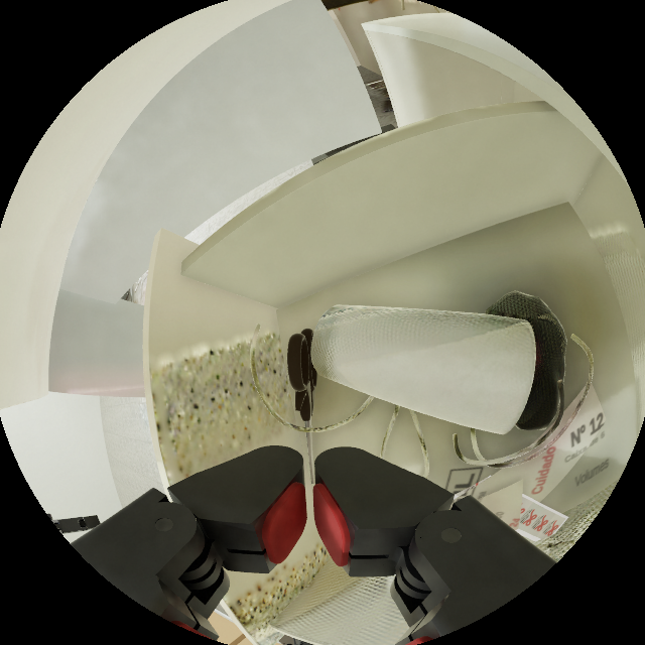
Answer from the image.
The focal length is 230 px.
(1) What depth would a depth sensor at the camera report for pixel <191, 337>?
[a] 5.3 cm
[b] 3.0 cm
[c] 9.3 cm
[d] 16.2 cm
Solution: d
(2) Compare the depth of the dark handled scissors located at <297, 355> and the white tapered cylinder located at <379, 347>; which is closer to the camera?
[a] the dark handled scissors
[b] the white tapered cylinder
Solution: b
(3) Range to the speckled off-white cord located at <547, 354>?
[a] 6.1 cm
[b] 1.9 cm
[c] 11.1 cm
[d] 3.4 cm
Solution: c
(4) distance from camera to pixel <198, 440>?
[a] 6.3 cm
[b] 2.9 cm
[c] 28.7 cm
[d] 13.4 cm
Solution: d
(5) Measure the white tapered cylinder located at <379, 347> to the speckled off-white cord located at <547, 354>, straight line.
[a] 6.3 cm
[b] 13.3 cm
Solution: b
